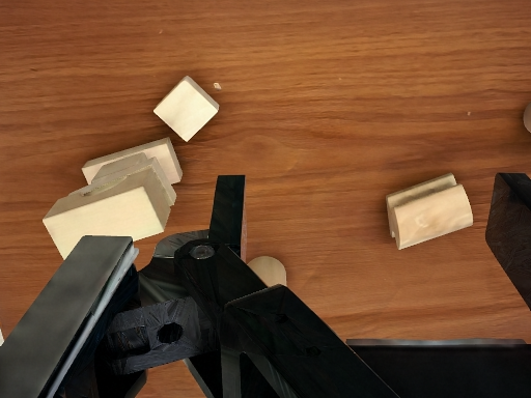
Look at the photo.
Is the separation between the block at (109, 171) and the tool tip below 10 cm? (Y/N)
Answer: N
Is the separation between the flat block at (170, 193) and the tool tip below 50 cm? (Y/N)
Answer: Y
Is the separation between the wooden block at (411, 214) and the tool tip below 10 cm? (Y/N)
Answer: N
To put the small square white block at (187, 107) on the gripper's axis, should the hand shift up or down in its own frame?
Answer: Go down.
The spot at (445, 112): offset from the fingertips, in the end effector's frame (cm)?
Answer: In the end effector's own frame, reaching the spot at (445, 112) takes a move of 9.3 cm right, 5.3 cm down and 22.9 cm forward.
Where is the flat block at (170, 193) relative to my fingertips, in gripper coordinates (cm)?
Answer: Move the gripper 8.4 cm left, 8.5 cm down and 17.3 cm forward.
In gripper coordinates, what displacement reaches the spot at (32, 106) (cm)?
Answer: The hand-frame displacement from the fingertips to the spot at (32, 106) is 18.0 cm left, 4.9 cm down and 23.0 cm forward.
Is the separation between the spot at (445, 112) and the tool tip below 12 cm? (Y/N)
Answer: N
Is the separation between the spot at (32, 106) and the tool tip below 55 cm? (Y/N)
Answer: Y
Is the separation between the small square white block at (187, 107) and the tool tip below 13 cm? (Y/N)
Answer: N
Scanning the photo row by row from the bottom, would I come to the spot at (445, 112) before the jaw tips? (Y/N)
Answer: N.
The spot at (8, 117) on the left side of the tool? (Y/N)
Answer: Y
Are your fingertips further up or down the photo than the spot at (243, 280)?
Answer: In the photo, the fingertips appear further up.
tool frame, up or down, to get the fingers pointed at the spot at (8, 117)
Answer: To aim directly at the spot at (8, 117), the end effector must shift, in its own frame, down.
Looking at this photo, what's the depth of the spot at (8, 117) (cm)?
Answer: Close to 40.0 cm.
